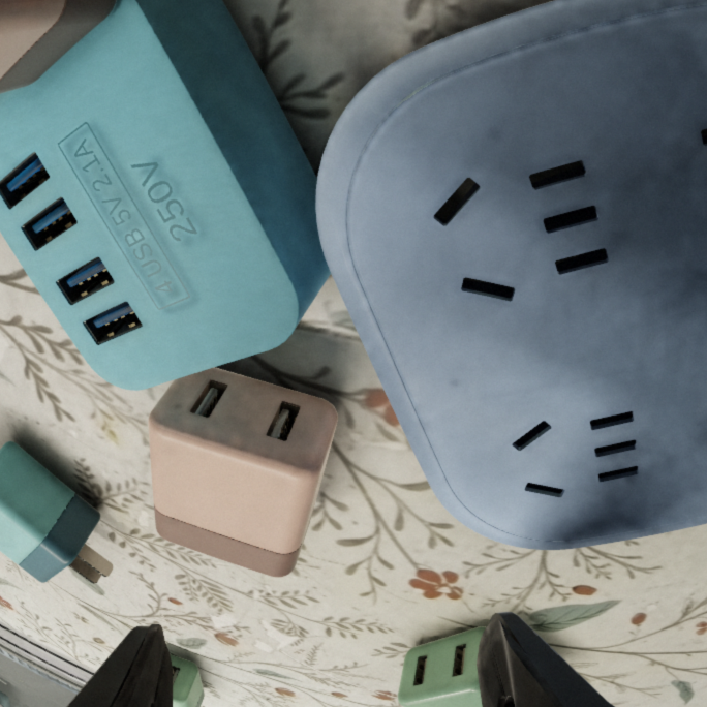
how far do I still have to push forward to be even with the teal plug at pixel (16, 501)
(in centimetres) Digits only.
7.1
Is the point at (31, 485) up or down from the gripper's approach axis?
down
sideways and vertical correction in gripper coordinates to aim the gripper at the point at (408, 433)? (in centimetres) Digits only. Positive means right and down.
[1.5, -3.8]
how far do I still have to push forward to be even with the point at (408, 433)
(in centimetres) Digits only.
1.9
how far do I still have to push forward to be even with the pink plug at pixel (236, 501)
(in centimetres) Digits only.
3.6
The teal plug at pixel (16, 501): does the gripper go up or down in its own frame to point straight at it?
down
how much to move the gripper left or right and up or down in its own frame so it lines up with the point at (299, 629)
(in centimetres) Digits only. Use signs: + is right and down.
[-0.3, 9.8]
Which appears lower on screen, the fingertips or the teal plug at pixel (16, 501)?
The fingertips
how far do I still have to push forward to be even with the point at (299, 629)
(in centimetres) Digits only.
7.8
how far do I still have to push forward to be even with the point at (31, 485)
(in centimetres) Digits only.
8.0
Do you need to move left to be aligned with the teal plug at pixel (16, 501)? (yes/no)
Yes
